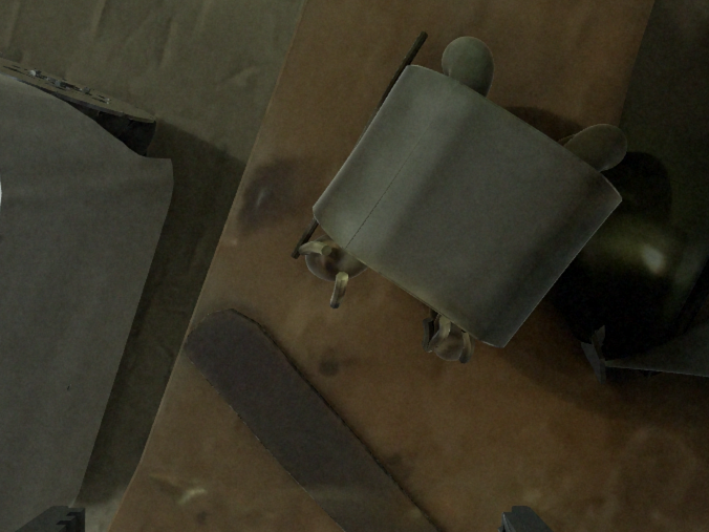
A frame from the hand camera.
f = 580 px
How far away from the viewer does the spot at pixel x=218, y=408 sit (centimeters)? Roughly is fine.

Looks like 20 centimeters.

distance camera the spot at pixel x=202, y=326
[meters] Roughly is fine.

It's about 0.20 meters away.

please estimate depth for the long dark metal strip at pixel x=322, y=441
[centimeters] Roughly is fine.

Maybe 20 centimeters.

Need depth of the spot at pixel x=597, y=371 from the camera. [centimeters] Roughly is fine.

Estimated at 17 centimeters.

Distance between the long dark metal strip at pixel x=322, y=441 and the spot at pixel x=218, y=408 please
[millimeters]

roughly 39 millimeters

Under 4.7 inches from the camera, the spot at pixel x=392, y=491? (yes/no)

no

